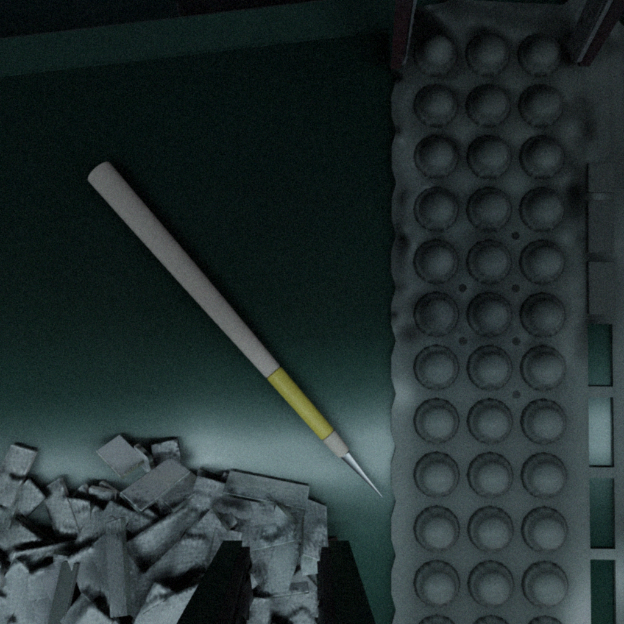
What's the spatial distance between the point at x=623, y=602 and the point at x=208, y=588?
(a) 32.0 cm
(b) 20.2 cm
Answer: b
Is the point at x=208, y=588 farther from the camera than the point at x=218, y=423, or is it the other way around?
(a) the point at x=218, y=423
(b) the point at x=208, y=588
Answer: a
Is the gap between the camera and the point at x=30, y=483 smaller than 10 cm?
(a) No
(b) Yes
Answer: a
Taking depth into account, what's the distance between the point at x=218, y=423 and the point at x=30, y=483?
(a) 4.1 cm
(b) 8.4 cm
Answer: b
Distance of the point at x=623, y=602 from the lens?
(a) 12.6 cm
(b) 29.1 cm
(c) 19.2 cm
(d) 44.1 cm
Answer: c
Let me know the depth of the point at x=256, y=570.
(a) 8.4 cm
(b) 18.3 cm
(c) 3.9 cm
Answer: b
